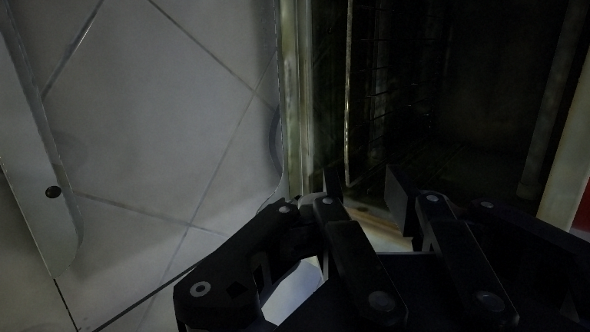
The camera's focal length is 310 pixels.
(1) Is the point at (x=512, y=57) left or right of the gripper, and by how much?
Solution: Something like 17.0 centimetres right.
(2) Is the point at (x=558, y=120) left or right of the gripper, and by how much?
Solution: Something like 21.0 centimetres right.
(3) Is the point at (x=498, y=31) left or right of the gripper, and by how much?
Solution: Something like 15.7 centimetres right.
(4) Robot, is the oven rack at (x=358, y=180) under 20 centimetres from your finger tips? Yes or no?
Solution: Yes.
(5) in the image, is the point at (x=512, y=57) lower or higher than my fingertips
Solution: In the image, the point at (x=512, y=57) appears higher than the fingertips.
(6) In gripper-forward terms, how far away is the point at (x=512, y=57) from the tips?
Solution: It's 16.7 centimetres.
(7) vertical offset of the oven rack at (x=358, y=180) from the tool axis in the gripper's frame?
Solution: Go 3.3 centimetres down.
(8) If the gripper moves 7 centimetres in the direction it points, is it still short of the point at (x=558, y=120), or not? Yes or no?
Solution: Yes.
